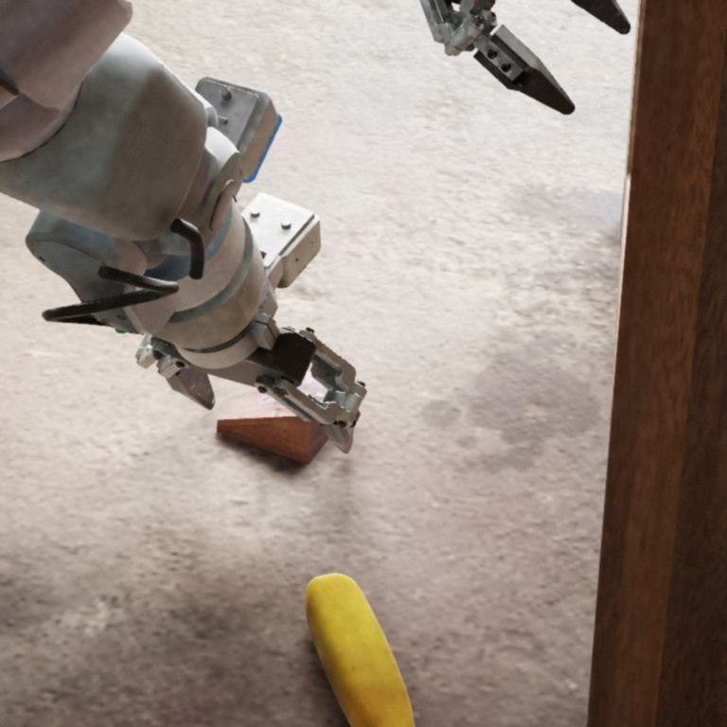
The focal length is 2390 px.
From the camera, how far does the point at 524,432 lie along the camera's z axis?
1.415 m

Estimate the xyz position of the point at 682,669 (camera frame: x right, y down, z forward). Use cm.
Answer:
(13.2, 12.6, 98.4)

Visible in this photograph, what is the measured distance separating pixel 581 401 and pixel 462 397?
7.2 centimetres

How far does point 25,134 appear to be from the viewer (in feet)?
2.866

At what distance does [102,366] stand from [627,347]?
24.47 inches

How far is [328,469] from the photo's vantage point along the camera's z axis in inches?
54.36

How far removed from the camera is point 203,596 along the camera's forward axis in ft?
4.227

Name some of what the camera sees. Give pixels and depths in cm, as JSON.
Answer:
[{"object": "yellow handled chisel", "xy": [345, 633], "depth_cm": 121.6}]

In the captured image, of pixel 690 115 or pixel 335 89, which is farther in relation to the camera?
pixel 335 89

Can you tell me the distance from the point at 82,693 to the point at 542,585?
25.8 centimetres

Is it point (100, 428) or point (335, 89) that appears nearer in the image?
point (100, 428)

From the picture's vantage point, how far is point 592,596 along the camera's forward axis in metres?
1.295

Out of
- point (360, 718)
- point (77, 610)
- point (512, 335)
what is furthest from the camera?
point (512, 335)

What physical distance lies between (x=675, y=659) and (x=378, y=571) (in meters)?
0.348

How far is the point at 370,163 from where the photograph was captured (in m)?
1.671

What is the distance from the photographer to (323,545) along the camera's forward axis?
1.325 meters

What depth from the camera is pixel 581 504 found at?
1.360m

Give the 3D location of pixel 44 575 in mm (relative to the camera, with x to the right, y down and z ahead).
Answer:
(-173, 115, 1301)
